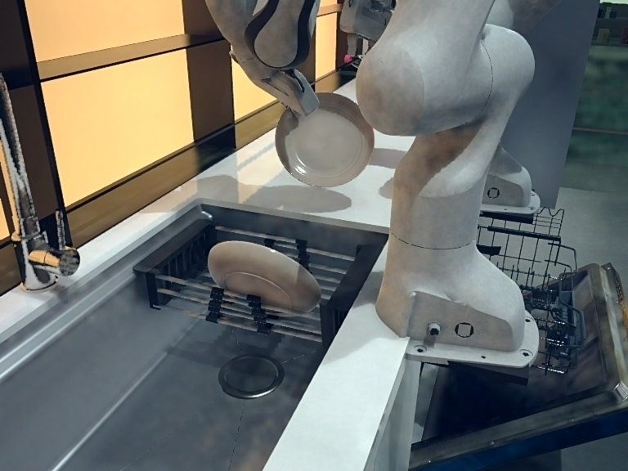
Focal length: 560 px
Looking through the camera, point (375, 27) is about 51 inches away.
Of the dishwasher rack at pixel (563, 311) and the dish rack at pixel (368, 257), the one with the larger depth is the dishwasher rack.
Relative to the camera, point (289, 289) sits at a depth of 33 inches.
